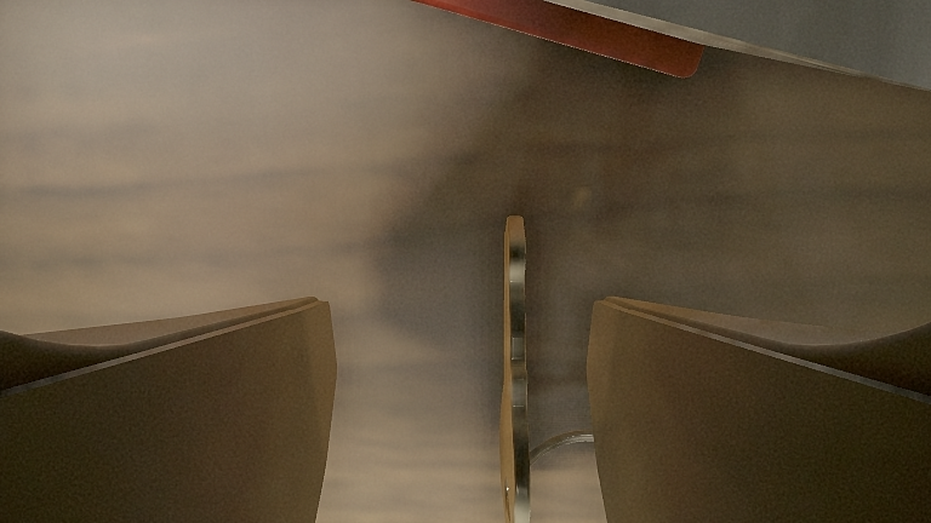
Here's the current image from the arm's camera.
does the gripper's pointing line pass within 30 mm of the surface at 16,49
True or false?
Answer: False.
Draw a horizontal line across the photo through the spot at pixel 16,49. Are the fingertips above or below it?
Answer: Below.
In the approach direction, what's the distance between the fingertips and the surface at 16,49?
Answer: 23 mm.
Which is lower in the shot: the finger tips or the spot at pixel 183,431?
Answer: The spot at pixel 183,431.
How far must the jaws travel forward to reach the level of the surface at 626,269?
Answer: 14 mm.
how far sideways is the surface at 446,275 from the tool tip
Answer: 2 mm to the left.
